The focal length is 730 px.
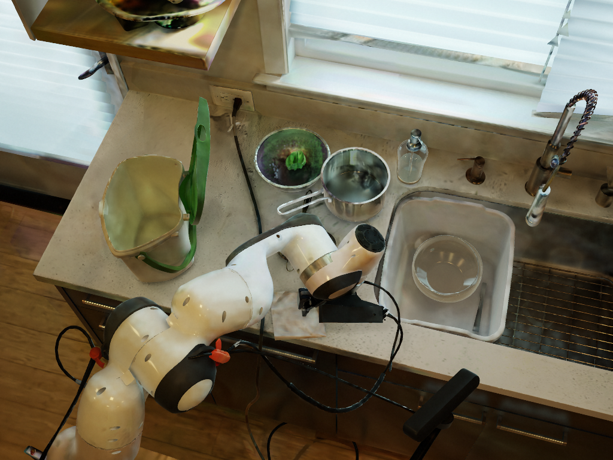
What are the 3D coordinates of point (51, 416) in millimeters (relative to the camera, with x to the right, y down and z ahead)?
(-900, 657, 2571)

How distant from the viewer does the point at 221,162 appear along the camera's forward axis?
6.496 ft

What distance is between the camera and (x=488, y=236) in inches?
77.67

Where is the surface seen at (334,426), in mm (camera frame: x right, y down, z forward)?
(88, 624, 2313)

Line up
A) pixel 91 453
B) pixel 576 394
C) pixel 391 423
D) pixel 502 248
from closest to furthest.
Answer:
pixel 91 453, pixel 576 394, pixel 502 248, pixel 391 423

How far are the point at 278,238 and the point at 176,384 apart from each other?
376 millimetres

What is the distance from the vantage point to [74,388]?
262.1 cm

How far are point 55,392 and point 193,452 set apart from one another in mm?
559

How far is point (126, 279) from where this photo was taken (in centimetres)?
180.5

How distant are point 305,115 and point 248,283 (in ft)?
2.887

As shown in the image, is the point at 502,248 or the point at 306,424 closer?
the point at 502,248

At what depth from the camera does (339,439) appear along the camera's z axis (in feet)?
8.179

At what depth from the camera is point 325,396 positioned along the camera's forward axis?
2.074 meters

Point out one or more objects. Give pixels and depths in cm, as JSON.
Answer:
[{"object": "bowl", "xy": [434, 270], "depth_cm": 203.3}, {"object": "sink grid", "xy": [600, 295], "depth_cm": 198.0}, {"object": "lidded bin", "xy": [140, 230], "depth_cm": 187.2}, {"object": "dark cord", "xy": [237, 102], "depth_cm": 200.6}, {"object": "steel pot", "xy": [349, 184], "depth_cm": 191.6}, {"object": "clear soap pump bottle", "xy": [415, 164], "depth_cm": 182.2}]

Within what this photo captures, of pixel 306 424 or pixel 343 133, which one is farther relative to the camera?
pixel 306 424

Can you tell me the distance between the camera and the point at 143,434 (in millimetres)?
2526

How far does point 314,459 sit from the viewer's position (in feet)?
8.073

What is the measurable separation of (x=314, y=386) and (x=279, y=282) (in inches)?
15.69
